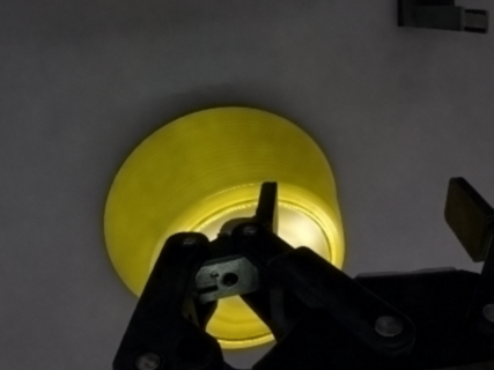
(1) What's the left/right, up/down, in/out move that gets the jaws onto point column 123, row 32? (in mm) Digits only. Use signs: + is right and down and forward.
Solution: (-132, -72, 56)
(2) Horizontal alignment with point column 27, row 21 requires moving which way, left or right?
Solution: left
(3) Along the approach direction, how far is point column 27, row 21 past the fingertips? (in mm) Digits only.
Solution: 34
